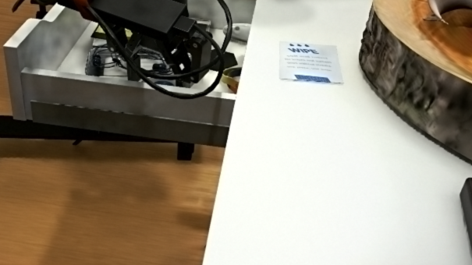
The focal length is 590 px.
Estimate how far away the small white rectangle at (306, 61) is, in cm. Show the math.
Actual span ≈ 5.9 cm
Edges: (279, 59), (339, 64)
Span in pixels = √((339 - 279)² + (64 - 59)²) = 60 px
Distance from the camera = focal length · actual span / span in pixels = 590 · 5.9 / 60 = 58.0 cm
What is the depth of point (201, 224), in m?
1.45
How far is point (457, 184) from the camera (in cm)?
43.6
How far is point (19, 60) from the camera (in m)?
0.68
